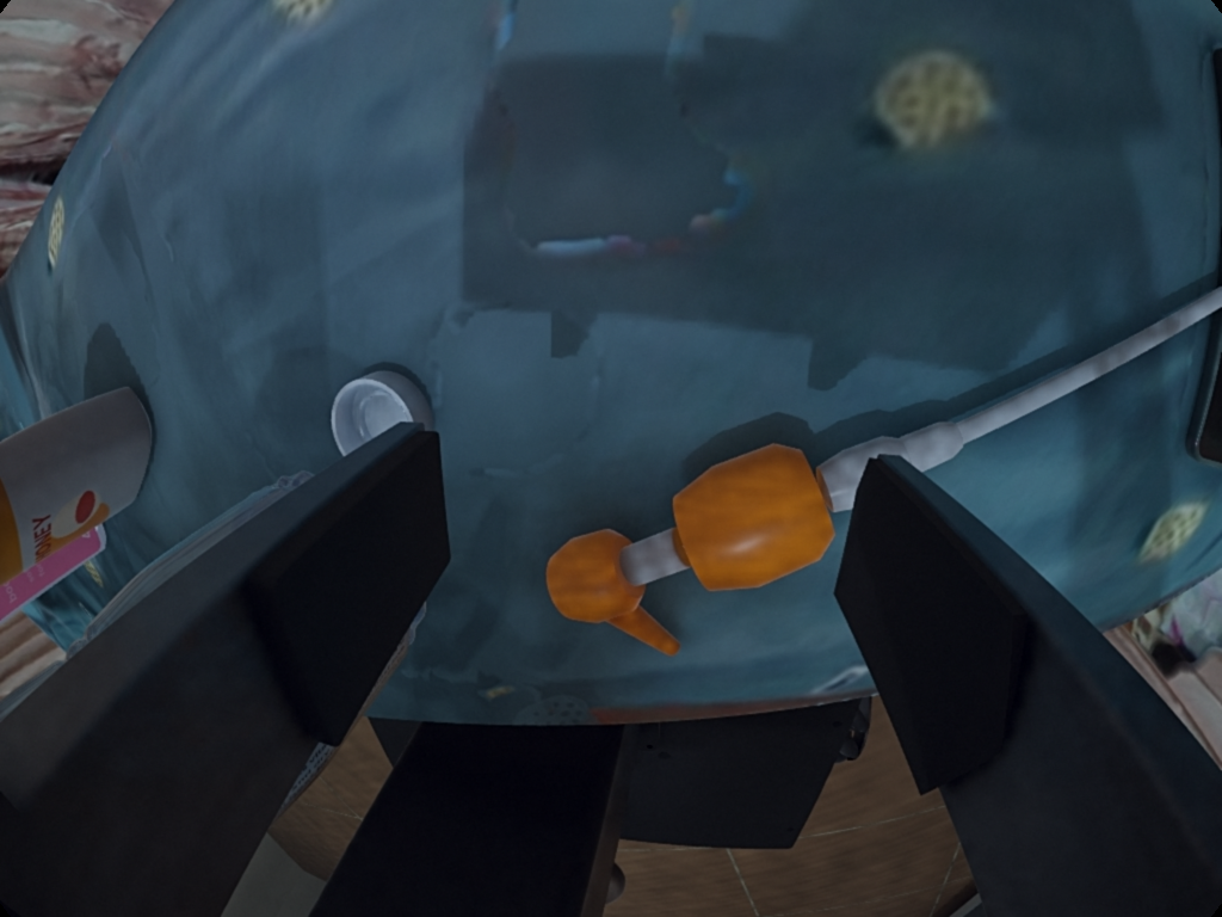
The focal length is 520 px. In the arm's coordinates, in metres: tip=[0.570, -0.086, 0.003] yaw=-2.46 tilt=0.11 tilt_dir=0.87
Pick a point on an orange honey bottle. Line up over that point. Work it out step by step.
Orange honey bottle: pixel (63, 465)
Where the gripper would land: (678, 390)
Offset right in the image ≈ -0.254 m
Offset up in the image ≈ -0.029 m
Image right, in the arm's axes = (cos(yaw), sin(yaw)) = (cos(-2.46), sin(-2.46)) = (-0.777, -0.630)
Image up, in the arm's axes = (-sin(yaw), cos(yaw)) = (0.630, -0.777)
Move = offset right * image right + offset up * image up = -0.254 * (-0.777, -0.630) + (-0.029) * (0.630, -0.777) = (0.179, 0.183) m
New position = tip + move = (0.570, -0.086) + (0.179, 0.183) = (0.749, 0.097) m
Length of the move = sqrt(0.179^2 + 0.183^2) = 0.256 m
Lined up before moving (within 0.02 m)? 0.256 >= 0.02, so no
